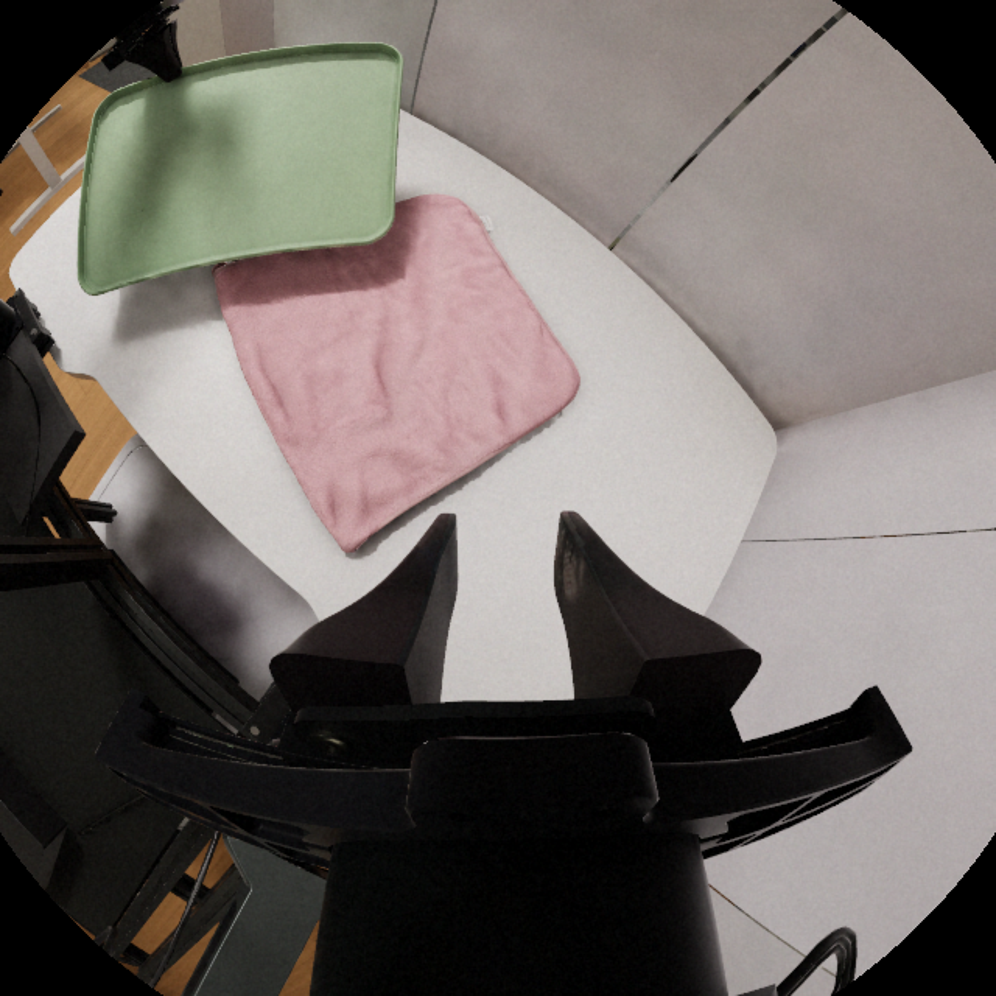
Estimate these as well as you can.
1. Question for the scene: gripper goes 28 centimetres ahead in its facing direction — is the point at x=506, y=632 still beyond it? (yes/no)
no
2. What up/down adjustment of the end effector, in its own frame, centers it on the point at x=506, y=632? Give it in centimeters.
25.5 down
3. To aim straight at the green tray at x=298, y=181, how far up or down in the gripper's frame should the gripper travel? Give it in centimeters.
20.3 up
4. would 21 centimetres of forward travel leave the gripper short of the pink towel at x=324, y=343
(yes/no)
yes
